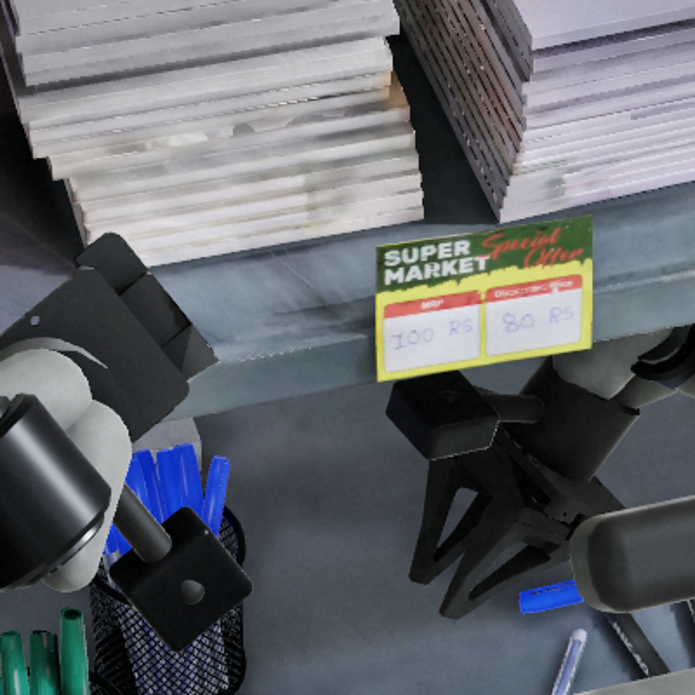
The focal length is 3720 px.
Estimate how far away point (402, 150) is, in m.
1.698
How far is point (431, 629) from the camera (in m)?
2.046
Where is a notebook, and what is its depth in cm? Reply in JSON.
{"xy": [542, 61], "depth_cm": 163.4}
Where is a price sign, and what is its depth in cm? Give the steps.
Pixel: (461, 308)
Edges: (377, 313), (592, 282)
Apparent span = sqrt((592 - 377)^2 + (313 - 282)^2) = 217 px
Physical span ≈ 10.0 cm
Depth = focal length * physical span / apparent span = 3720 * 10.0 / 217 = 171.4 cm
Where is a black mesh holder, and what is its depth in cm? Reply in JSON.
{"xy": [122, 675], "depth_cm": 197.8}
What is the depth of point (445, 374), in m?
1.869
